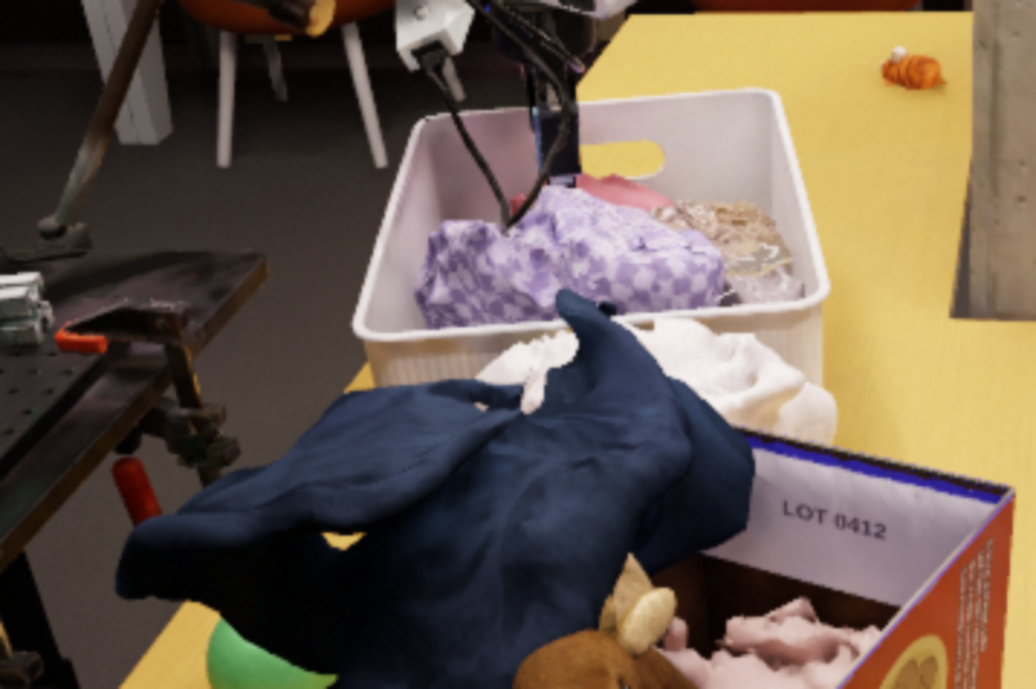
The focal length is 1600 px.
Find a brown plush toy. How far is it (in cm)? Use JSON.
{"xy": [609, 684], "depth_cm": 50.1}
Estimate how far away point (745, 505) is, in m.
0.69
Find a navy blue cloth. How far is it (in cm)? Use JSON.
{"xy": [531, 516], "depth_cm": 53.7}
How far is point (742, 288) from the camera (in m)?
1.10
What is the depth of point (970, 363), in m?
1.21
